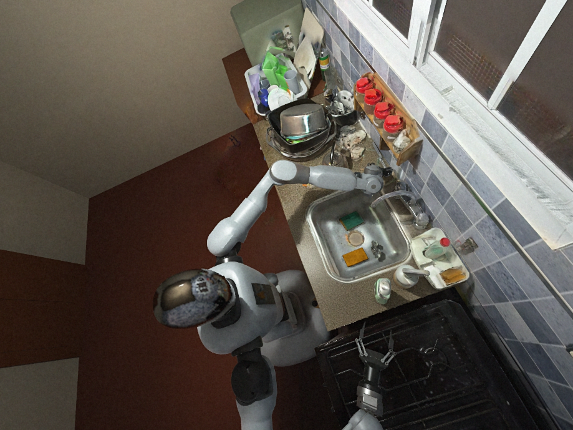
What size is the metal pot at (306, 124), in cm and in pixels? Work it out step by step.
Physical span ≈ 23.7 cm
Edges: (280, 124), (324, 115)
Span in the image = sqrt((324 - 280)^2 + (124 - 115)^2) = 45 px
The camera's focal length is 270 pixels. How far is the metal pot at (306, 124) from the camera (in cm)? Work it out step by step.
Distance = focal length * physical span / span in the image = 270 * 23.7 / 45 = 142.2 cm
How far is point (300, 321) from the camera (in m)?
1.68
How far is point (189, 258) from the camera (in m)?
2.48
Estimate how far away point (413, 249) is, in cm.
113.3
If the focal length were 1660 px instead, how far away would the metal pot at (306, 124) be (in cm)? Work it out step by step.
Distance = focal length * physical span / span in the image = 1660 * 23.7 / 45 = 874.3 cm
